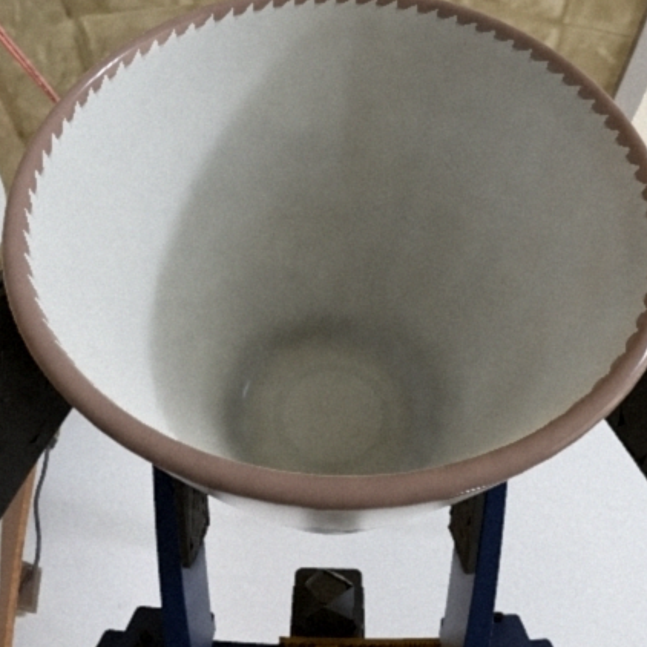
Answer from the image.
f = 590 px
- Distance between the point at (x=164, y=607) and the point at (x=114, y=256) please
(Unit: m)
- About 0.093 m, straight-line.
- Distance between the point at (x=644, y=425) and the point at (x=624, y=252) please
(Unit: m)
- About 0.024 m, straight-line.
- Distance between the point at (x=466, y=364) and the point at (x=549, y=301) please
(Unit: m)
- About 0.036 m, straight-line.
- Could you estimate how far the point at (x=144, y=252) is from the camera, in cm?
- It's about 9.9 cm away.
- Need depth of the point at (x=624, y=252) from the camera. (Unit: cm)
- About 6.9 cm from the camera.
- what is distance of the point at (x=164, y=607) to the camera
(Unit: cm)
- It's about 13.2 cm away.
